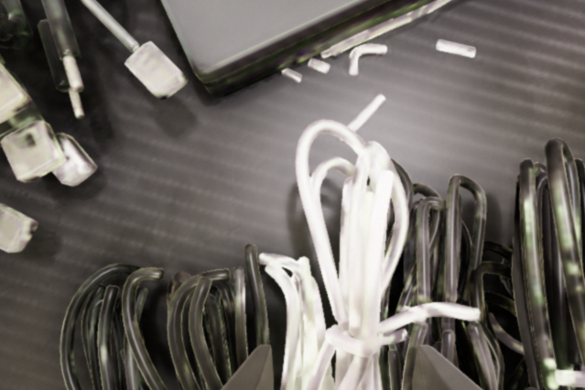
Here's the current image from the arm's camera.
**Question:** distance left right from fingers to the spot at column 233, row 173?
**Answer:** It comes to 3.5 cm left.

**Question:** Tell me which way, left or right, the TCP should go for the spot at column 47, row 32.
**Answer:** Left, no doubt.

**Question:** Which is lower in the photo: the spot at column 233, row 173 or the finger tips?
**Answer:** In the photo, the finger tips appear lower than the spot at column 233, row 173.

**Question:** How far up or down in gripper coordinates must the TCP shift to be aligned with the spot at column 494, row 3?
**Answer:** You'd move 7.8 cm up.

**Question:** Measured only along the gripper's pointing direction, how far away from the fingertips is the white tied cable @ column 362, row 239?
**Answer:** 1.3 cm.

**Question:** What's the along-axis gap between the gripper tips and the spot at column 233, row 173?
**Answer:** Approximately 6.0 cm.

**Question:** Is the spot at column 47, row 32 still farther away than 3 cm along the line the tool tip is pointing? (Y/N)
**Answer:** Y

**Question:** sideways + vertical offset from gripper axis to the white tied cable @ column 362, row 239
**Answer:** It's 0.4 cm right and 2.7 cm up.

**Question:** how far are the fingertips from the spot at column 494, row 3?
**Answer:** Close to 13.0 cm.

